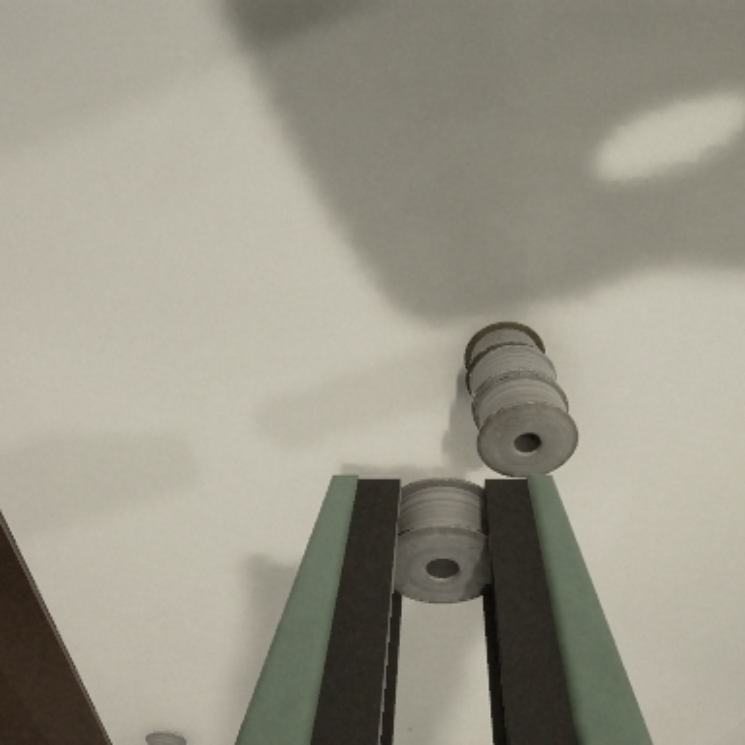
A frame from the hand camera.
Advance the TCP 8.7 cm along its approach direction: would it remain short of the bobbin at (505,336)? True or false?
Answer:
false
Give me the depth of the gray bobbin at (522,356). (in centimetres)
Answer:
roughly 11.9 cm
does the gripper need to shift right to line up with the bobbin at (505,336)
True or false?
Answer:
true
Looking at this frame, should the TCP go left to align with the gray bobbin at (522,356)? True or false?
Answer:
false
